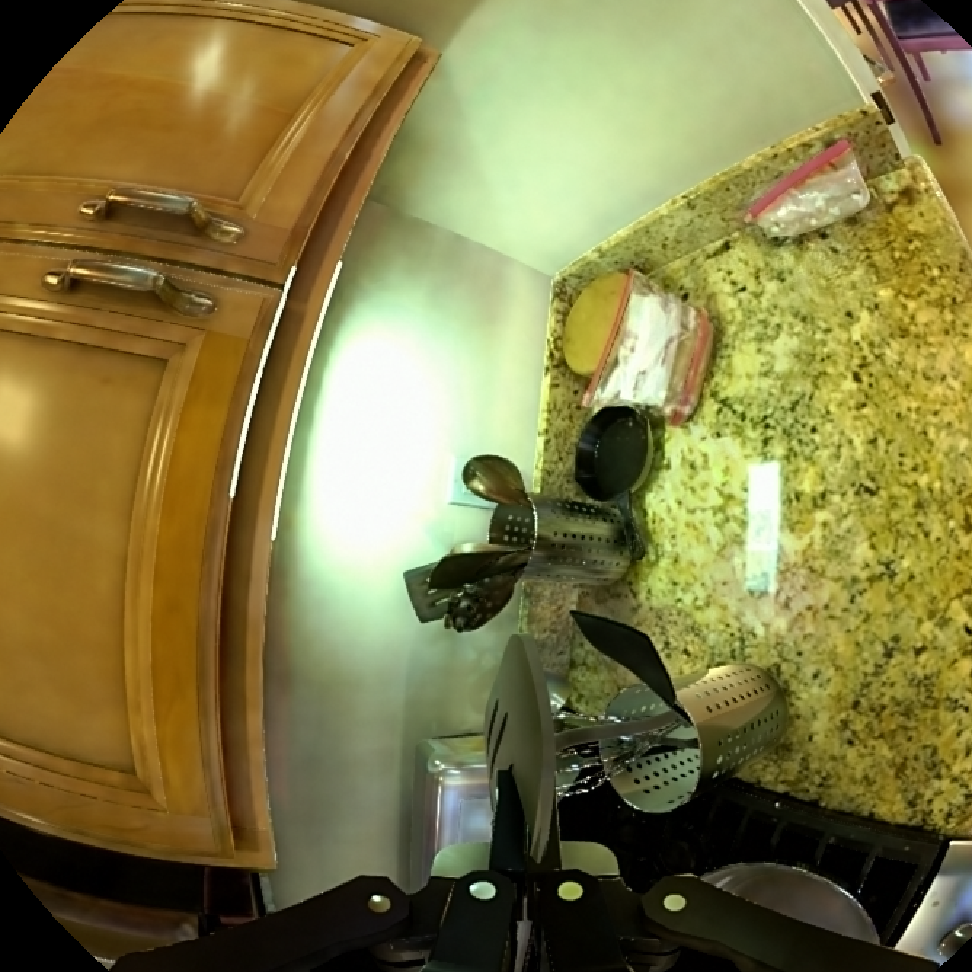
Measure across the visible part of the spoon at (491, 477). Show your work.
True span ≈ 8.4 cm
Edge pixels: (463, 470), (525, 486)
Span in pixels = √((525 - 463)² + (486 - 470)²) = 64 px
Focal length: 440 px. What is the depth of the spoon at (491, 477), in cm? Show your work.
Distance = focal length · true span / span in pixels = 440 · 8.4 / 64 = 57.8 cm
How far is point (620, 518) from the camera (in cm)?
62.3
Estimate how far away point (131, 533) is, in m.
0.163
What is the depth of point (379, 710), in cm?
53.1
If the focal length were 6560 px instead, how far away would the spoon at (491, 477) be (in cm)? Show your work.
Distance = focal length · true span / span in pixels = 6560 · 8.4 / 64 = 861.0 cm
